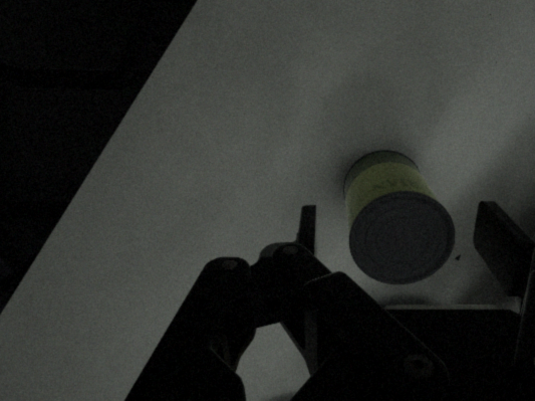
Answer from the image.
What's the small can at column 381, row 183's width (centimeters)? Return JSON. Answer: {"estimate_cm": 4.2}
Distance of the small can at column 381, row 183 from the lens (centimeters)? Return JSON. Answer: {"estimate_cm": 16.7}
